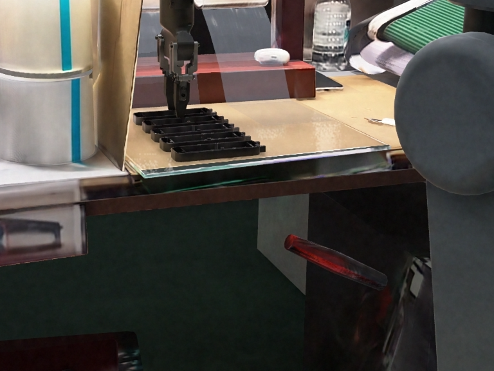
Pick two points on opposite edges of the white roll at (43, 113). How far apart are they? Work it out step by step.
True size ≈ 11.0 cm
Edge pixels: (42, 78), (45, 164)
Size in pixels = √((45 - 42)² + (164 - 78)²) = 86 px
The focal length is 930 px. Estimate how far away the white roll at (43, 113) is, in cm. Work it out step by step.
Distance from the camera = focal length × true size / size in pixels = 930 × 11.0 / 86 = 119.0 cm
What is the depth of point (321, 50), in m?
1.75
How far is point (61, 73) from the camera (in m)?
1.18
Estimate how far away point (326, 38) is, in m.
1.74
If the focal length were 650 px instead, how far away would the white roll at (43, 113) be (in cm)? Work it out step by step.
Distance from the camera = focal length × true size / size in pixels = 650 × 11.0 / 86 = 83.1 cm
